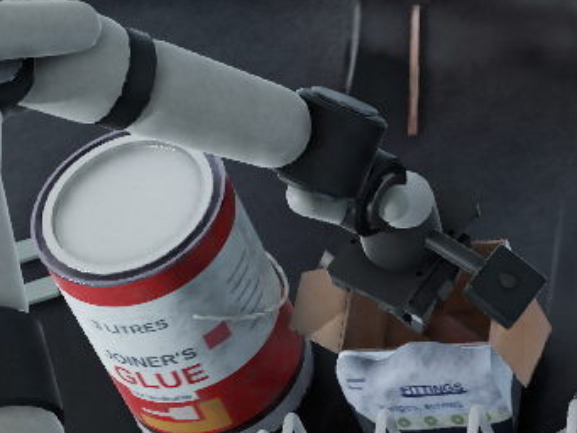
Question: Which has the larger distance to the camera, the red white glue tin at (173,327) or the surface at (105,78)?
Answer: The red white glue tin at (173,327).

Question: What's the as-the-crow-flies distance from the red white glue tin at (173,327) to the surface at (491,210)?
Answer: 0.31 metres.

Question: The surface at (217,210) — depth?
Answer: 2.06 metres.

Question: If you stretched a string from the surface at (472,323) straight to the surface at (510,139), how long would it be?
Answer: 0.18 metres.

Question: Quick sanity check: the surface at (510,139) more than 3.3 metres out from the camera?
Answer: No.

